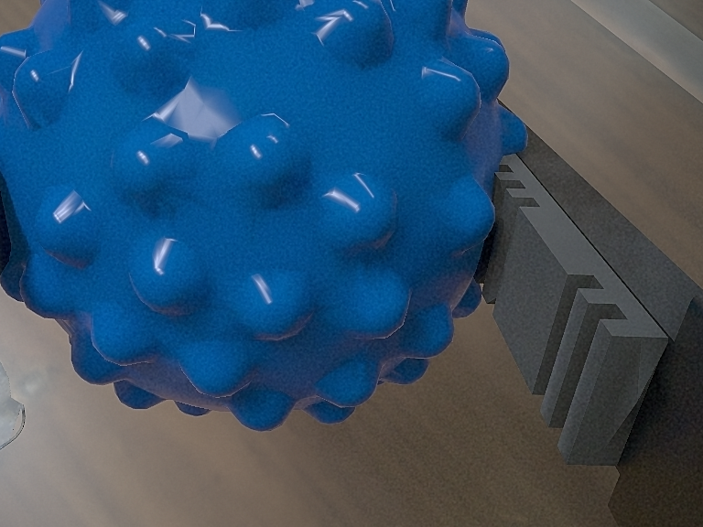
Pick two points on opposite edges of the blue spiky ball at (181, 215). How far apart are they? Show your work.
Physical span ~ 4.6 cm
Edges: (5, 215), (495, 215)
Apparent span = 495 - 5 = 490 px
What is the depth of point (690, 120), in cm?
20.4
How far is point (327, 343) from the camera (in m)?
0.07
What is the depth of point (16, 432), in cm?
16.9
